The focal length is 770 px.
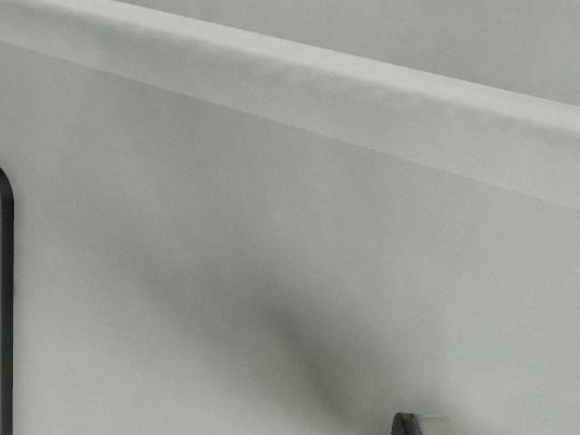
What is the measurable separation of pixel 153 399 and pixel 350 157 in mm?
59

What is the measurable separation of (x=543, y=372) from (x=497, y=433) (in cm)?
1.1

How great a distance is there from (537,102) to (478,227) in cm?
1.8

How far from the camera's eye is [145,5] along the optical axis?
0.483 m

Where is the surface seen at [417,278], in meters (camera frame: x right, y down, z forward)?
(0.016, 0.008, 0.099)

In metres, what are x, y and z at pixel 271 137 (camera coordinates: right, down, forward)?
(-0.003, -0.011, 0.105)

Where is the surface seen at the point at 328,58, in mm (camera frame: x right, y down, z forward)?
(5, -22, 107)

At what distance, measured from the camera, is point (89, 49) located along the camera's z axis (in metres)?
0.117

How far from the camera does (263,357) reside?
116mm

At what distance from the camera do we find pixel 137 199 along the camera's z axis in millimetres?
121

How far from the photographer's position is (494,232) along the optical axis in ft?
0.304

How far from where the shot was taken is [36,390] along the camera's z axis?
0.148m

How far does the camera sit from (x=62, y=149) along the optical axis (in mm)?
126

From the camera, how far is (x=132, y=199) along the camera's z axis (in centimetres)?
12.1

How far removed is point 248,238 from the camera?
111mm

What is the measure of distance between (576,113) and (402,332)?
0.035 meters
